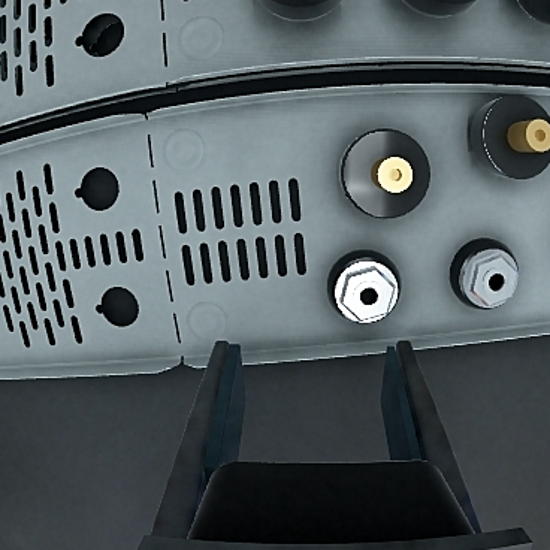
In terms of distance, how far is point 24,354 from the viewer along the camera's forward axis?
0.651ft

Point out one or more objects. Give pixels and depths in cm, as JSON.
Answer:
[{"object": "hexagonal nut fitting", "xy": [371, 263], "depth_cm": 16.8}, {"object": "grey chassis", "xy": [331, 227], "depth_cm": 17.7}, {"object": "black cylinder", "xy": [392, 183], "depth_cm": 14.0}]

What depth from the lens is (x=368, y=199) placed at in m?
0.157

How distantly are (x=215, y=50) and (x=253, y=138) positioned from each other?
37 millimetres

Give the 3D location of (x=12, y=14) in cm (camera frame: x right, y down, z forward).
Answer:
(-10.9, -10.8, 14.9)

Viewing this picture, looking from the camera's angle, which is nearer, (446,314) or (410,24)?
(410,24)

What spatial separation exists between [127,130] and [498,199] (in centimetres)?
15.0

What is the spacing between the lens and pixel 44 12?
0.149 m

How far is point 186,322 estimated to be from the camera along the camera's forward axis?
0.189m

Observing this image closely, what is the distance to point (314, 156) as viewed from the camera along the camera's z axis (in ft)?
0.560

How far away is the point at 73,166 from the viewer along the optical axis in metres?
0.176

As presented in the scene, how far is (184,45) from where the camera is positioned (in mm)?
150

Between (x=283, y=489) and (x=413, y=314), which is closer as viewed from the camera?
(x=283, y=489)

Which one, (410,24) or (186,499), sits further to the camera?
(410,24)

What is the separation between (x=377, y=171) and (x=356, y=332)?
72mm

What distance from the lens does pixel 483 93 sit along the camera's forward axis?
0.160 metres

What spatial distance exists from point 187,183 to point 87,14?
0.080 metres

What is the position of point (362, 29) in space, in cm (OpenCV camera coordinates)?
(2.9, -8.7, 14.6)
